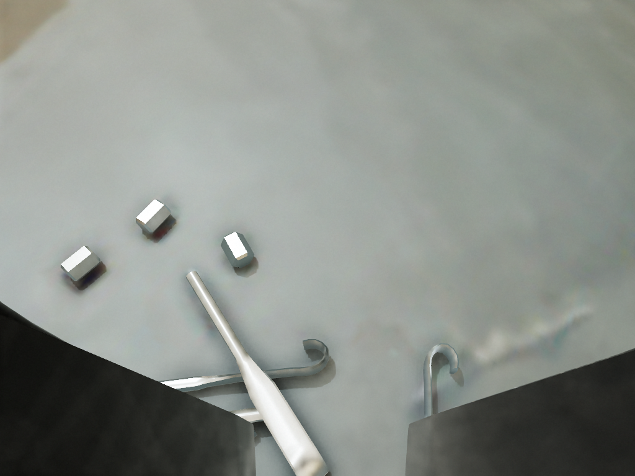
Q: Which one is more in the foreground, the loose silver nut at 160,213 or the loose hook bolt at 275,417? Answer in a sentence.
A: Of the loose hook bolt at 275,417 and the loose silver nut at 160,213, the one nearer the lens is the loose hook bolt.
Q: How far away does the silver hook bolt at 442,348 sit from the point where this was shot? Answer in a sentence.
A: The silver hook bolt at 442,348 has a depth from the camera of 7.5 in.
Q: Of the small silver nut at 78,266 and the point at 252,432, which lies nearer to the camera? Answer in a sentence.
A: Between the small silver nut at 78,266 and the point at 252,432, the lens is nearest to the point at 252,432.
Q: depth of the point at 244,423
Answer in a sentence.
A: From the lens, the point at 244,423 is about 2.8 in away.
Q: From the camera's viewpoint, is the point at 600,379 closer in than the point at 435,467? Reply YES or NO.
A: YES.
